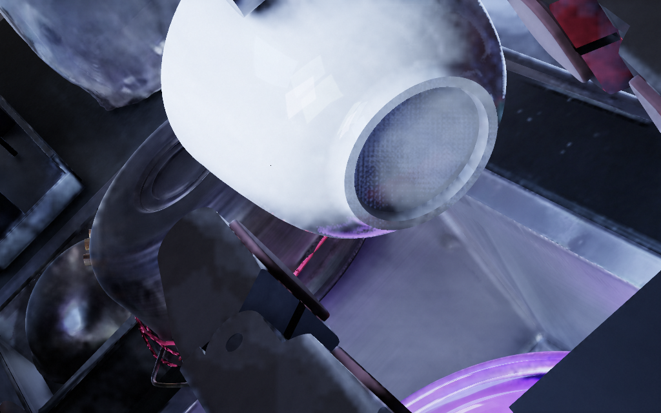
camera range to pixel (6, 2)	1.123 meters
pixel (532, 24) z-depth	0.303 meters
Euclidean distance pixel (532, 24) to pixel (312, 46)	0.057 meters
